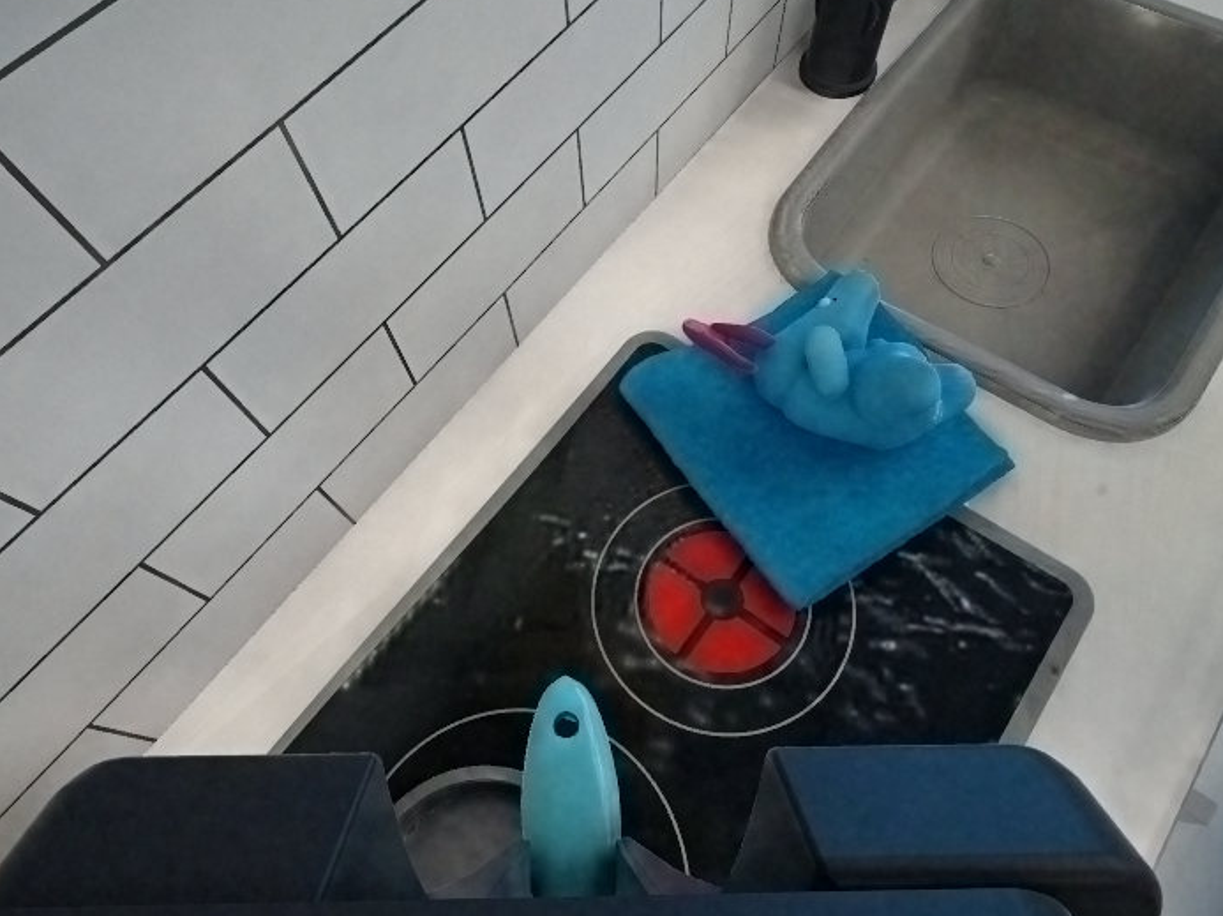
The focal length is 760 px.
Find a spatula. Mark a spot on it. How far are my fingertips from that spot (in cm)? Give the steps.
Where the fingertips would meet: pixel (569, 856), depth ~ 15.1 cm
Spatula: pixel (569, 810), depth ~ 15.1 cm
Forward = object depth - fingertip depth = 15.1 - 15.1 = 0.0 cm
Right of the fingertips ~ 0.0 cm
Down from the fingertips ~ -0.9 cm
Straight-line distance = sqrt(forward**2 + right**2 + down**2) = sqrt(0.0**2 + 0.0**2 + (-0.9)**2) = 0.9 cm
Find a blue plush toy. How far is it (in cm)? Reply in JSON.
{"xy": [872, 410], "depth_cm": 24.4}
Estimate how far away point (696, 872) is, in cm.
23.4
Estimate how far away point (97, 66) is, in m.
0.134
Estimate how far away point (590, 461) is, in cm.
29.1
